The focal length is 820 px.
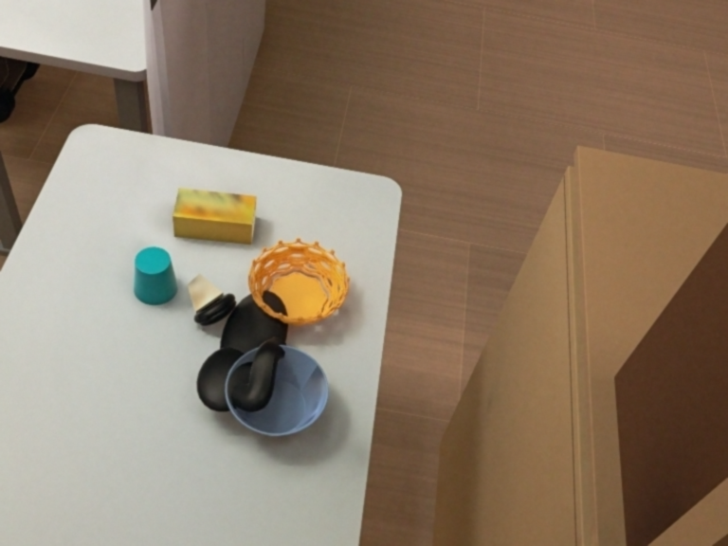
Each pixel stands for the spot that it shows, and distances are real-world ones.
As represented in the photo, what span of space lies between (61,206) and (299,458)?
1.935 feet

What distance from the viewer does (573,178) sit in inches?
49.04

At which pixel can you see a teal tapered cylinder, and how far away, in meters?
[149,266], 1.218 meters

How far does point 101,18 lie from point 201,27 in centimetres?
26.9

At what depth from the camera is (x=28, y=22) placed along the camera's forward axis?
1624 mm

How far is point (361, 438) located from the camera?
3.844 feet

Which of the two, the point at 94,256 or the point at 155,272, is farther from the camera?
the point at 94,256

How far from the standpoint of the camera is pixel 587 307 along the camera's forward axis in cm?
104.1

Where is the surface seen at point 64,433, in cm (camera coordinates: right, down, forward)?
(-40.6, 21.8, 111.7)

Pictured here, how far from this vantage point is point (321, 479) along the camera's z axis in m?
1.126

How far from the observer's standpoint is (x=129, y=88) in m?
1.665

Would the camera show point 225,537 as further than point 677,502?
Yes

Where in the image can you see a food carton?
(227,209)

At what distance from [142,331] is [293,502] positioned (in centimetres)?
34.9

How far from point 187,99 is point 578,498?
1214mm

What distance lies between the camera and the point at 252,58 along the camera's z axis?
2727 mm

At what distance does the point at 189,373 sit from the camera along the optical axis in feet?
3.932

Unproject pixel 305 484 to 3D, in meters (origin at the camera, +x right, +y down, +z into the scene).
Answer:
(-0.079, 0.288, 1.118)
